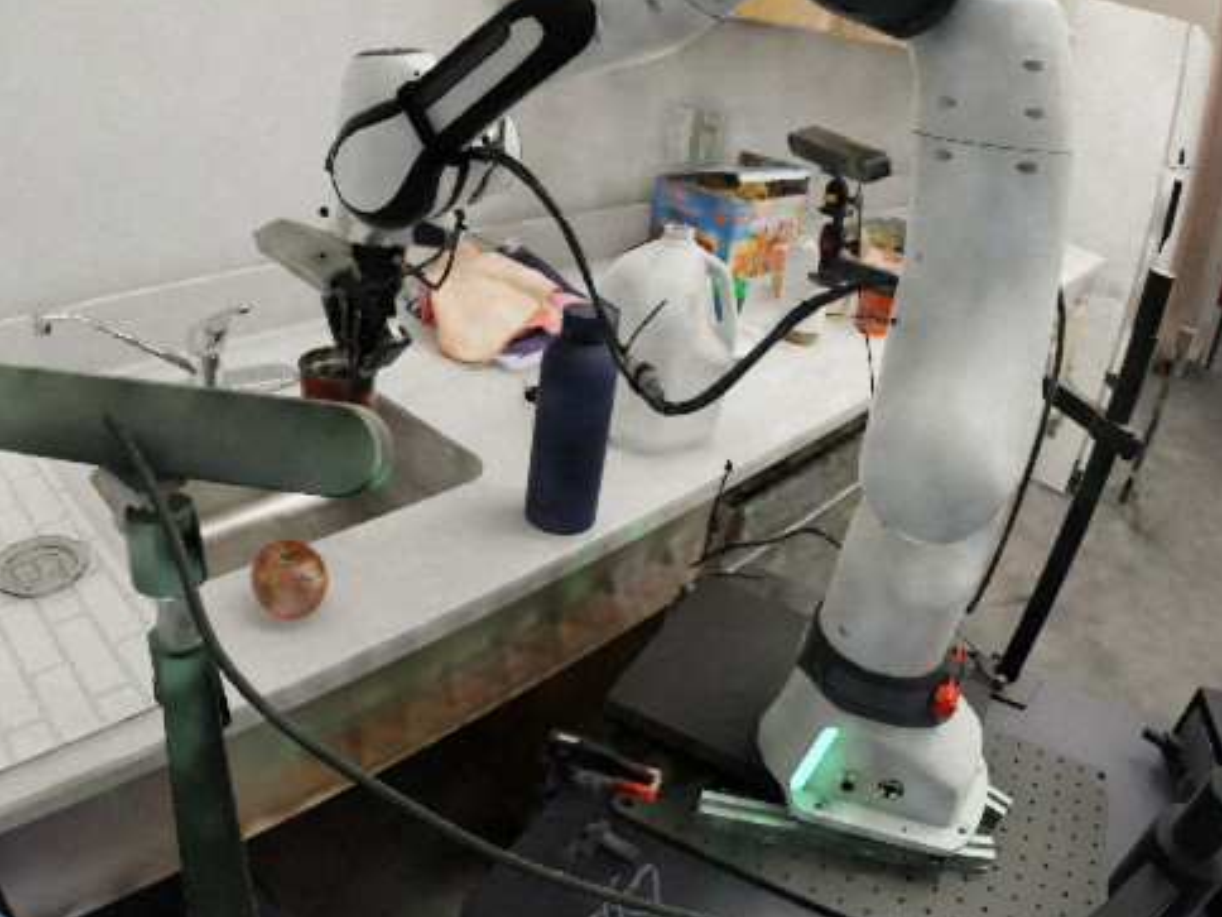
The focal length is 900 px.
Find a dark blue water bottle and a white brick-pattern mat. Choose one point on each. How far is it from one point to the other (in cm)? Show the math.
Dark blue water bottle: at (556, 483), depth ≈ 83.4 cm
White brick-pattern mat: at (79, 665), depth ≈ 63.4 cm
Offset in the image plane ≈ 40.6 cm
Depth offset = 83.4 − 63.4 = 20.0 cm
Total distance = √(offset in the image plane² + depth offset²) = √(40.6² + 20.0²) = 45.3 cm
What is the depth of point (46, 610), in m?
0.69
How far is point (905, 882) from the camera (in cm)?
62.5
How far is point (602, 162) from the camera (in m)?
1.59
